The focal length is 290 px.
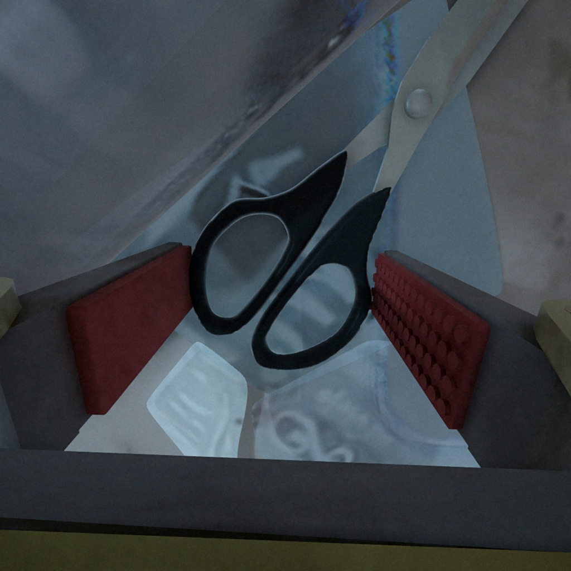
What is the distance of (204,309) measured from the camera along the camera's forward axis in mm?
101

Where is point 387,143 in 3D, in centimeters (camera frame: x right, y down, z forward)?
(3.1, -4.3, 8.9)

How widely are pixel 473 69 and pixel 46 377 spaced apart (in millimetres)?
124

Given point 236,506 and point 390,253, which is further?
point 390,253

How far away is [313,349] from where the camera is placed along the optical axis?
0.106m

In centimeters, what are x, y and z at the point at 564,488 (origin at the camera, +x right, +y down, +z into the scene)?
(1.9, 1.4, 2.0)

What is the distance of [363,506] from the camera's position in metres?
0.019

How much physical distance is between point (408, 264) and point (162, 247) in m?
0.072

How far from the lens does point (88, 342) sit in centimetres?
4.8

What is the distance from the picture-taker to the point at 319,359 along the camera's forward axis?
0.341 ft

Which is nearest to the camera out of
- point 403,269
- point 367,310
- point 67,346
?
point 67,346

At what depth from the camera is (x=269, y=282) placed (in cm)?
9.7

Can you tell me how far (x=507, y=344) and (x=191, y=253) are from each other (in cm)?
8.7

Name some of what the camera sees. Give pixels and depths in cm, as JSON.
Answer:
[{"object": "black scissors", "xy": [435, 66], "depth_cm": 8.3}, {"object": "translucent strip", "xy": [199, 419], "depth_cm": 11.5}]

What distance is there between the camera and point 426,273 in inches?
2.83

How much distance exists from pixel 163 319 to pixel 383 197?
73 millimetres

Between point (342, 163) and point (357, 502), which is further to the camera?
point (342, 163)

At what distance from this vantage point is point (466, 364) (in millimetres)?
49
